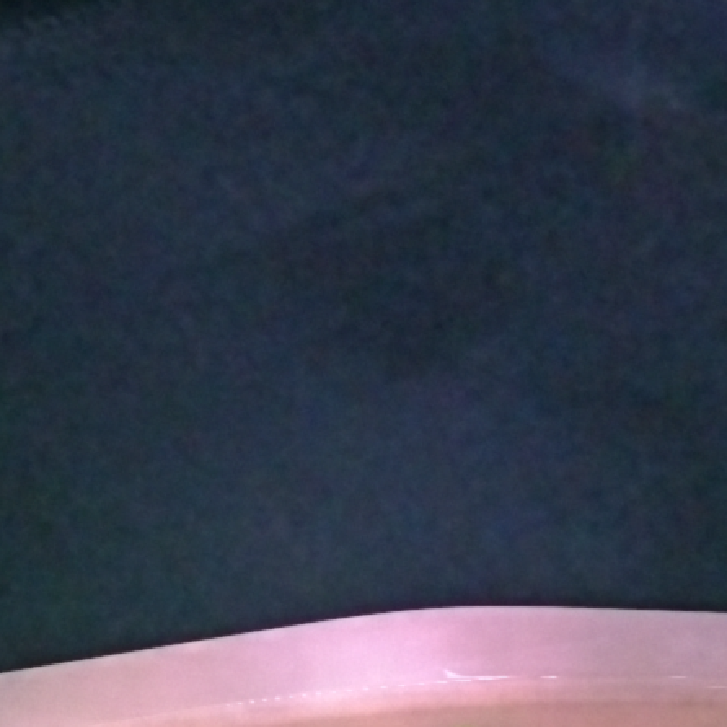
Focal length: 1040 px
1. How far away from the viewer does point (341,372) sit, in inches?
about 7.9 in
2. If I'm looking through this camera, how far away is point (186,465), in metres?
about 0.185 m
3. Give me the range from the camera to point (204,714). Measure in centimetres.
about 13.4 cm
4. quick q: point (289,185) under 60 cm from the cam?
yes
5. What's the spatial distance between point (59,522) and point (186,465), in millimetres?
about 23 mm
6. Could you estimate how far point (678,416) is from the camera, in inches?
about 7.4 in
